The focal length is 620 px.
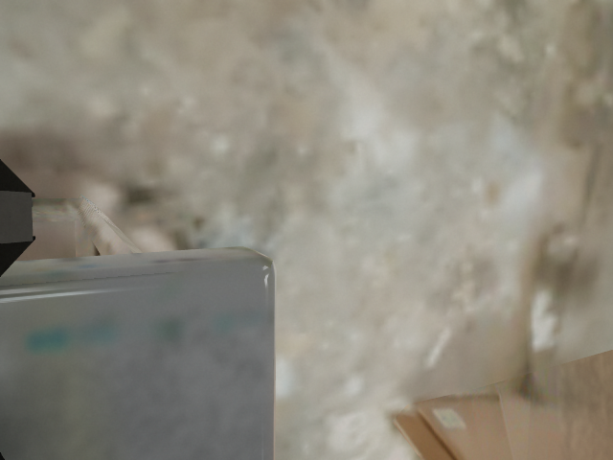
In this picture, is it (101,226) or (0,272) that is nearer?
(0,272)

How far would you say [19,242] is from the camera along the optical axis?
15.0cm

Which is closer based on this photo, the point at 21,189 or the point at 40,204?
the point at 21,189

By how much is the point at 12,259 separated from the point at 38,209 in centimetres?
69.4

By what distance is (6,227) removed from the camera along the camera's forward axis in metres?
0.143

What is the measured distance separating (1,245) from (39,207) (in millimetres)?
700

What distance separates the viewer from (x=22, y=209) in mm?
151

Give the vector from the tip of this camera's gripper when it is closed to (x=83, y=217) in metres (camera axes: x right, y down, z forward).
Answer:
(-0.174, -0.012, 0.561)

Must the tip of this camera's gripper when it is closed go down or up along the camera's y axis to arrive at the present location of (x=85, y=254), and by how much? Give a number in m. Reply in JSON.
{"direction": "down", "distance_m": 0.035}

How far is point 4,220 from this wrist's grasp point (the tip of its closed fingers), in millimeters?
18

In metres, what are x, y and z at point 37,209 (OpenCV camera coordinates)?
(-0.338, -0.026, 0.785)

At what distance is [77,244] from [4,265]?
715mm

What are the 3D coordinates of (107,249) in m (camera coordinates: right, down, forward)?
(-0.160, 0.016, 0.504)

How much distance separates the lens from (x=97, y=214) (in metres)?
0.653

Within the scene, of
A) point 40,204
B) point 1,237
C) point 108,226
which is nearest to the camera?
point 1,237

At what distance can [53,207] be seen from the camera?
31.26 inches

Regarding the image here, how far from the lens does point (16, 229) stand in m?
0.148

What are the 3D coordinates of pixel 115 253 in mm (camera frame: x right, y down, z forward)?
(-145, 18, 474)

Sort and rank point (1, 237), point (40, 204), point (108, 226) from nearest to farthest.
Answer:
point (1, 237) → point (108, 226) → point (40, 204)

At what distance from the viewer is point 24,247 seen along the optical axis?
0.152 meters

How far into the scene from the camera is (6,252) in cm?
14.4

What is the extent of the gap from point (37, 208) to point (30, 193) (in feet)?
2.255

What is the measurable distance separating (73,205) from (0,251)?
0.703 metres

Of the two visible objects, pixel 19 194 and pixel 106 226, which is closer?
pixel 19 194

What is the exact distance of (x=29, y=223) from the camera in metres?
0.154
